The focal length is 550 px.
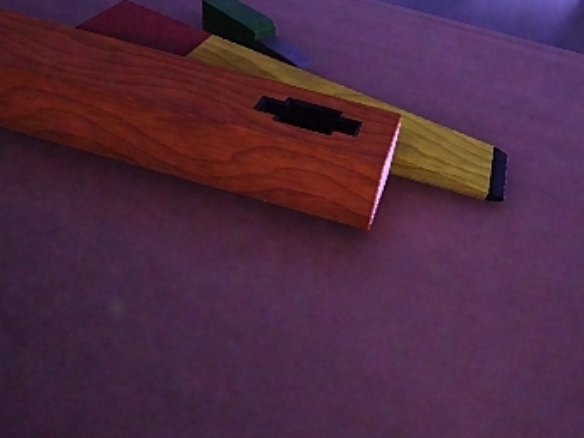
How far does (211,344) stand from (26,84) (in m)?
0.083

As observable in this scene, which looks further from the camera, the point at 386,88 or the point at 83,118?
the point at 386,88

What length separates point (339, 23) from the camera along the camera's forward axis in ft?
0.774

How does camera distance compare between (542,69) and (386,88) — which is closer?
(386,88)

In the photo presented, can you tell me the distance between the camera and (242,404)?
10.0 cm

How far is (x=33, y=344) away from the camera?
4.19 inches

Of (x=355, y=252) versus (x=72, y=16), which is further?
(x=72, y=16)

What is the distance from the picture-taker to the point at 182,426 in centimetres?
9.6

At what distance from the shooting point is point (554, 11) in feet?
4.727

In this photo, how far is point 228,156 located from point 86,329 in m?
0.051

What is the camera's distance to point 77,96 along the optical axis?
0.140 m

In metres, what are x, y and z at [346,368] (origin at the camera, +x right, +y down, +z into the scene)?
(0.011, 0.030, 0.107)

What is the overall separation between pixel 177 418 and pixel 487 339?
65 millimetres

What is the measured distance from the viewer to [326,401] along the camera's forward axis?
0.331 ft

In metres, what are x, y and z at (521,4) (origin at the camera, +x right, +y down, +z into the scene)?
(0.632, -0.589, 1.462)

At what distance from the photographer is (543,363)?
4.35 inches

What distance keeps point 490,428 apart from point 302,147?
72 millimetres
